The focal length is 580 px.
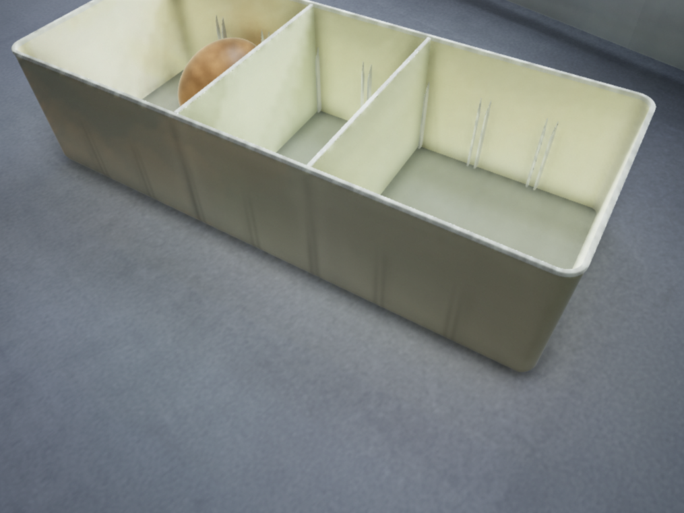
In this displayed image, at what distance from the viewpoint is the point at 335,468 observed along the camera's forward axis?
0.715ft

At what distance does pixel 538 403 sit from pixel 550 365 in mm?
19

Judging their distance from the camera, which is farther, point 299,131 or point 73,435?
point 299,131

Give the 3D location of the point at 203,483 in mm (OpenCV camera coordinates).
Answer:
(-52, 84, 215)

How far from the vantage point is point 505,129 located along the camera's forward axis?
29.9cm

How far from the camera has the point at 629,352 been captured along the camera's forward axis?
0.817 ft

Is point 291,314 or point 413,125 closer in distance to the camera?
point 291,314

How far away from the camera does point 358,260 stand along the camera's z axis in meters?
0.25

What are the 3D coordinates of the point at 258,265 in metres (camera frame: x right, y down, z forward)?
(-0.041, 0.005, 0.283)

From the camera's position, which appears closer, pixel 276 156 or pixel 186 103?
pixel 276 156

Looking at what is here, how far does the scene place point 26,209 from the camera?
31.0cm

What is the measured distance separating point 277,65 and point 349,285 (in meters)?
0.12

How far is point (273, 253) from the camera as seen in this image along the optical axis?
28.1cm

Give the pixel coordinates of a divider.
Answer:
(394, 134)

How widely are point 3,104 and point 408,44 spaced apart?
0.26 m

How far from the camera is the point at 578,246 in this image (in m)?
0.29

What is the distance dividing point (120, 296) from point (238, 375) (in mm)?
73

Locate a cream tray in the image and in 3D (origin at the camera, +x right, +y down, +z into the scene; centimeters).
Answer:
(461,238), at (4.2, -0.6, 20.3)

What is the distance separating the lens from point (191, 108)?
255 mm
